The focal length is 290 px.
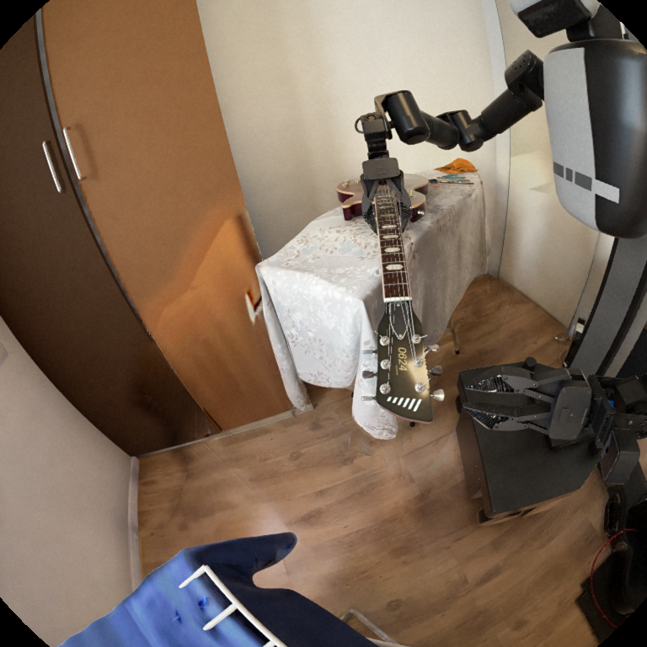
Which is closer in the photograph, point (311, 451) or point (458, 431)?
point (458, 431)

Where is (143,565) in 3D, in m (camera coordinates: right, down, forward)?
(-0.782, 1.053, 0.783)

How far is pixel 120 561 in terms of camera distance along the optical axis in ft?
2.305

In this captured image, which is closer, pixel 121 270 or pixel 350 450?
pixel 121 270

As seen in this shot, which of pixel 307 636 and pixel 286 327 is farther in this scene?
pixel 286 327

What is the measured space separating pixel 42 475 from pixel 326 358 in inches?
42.94

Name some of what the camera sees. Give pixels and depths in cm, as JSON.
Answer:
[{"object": "drying rack", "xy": [236, 605], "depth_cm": 21.9}, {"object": "wine red guitar", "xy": [407, 398], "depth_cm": 36.8}]

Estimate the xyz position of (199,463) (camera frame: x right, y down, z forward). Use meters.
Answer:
(-0.585, 0.660, 1.181)

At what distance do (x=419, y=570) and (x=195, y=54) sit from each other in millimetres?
1712

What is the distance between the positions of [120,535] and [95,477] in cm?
27.9

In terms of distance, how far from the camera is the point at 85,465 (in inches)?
32.31

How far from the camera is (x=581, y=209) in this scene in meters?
0.341

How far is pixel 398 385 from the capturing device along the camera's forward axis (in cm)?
37.9

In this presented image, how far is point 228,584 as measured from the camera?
0.976 ft

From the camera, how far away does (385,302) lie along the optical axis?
43.9cm

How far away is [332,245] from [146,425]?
1.096m

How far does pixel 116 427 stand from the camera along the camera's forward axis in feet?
3.385

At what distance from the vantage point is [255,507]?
1001mm
